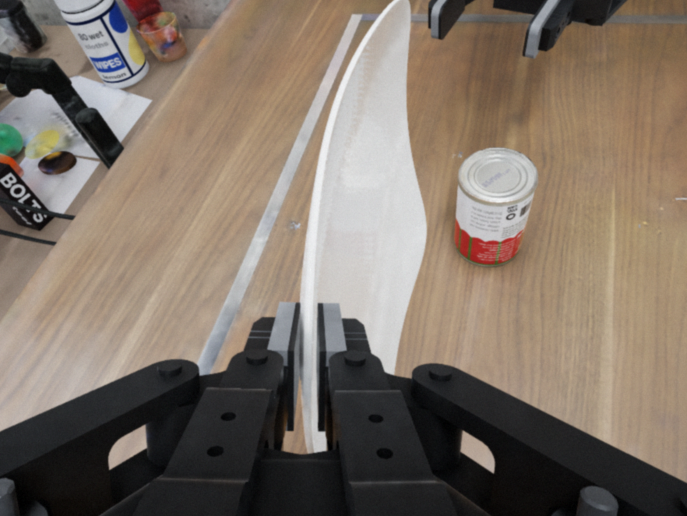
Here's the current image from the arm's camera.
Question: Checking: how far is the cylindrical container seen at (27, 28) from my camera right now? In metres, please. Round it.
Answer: 1.21 metres

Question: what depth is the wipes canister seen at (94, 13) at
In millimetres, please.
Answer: 955 millimetres

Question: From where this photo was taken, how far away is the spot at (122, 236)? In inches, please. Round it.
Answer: 24 inches

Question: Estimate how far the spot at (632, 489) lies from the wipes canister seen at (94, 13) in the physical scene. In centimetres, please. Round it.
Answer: 115 centimetres

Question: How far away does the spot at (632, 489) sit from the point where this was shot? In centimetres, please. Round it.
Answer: 8 centimetres

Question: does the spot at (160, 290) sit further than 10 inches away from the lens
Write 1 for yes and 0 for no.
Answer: 1

